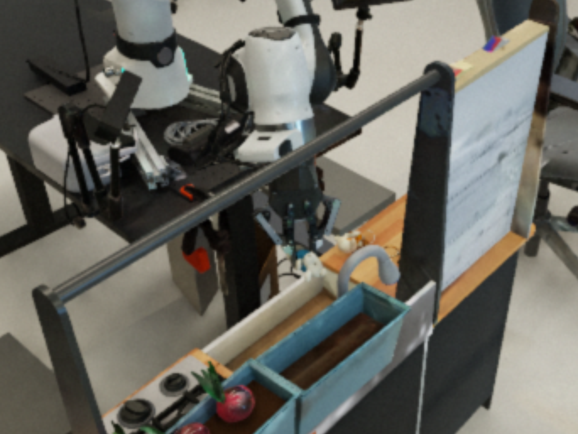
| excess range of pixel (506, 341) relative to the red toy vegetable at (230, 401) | 1.12 m. |
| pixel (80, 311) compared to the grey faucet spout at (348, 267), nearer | The grey faucet spout at (348, 267). |
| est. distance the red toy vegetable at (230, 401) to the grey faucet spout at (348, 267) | 0.32 m. |
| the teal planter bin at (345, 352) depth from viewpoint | 1.27 m. |
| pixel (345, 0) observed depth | 1.63 m. |
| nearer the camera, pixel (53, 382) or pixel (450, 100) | Pixel (450, 100). |
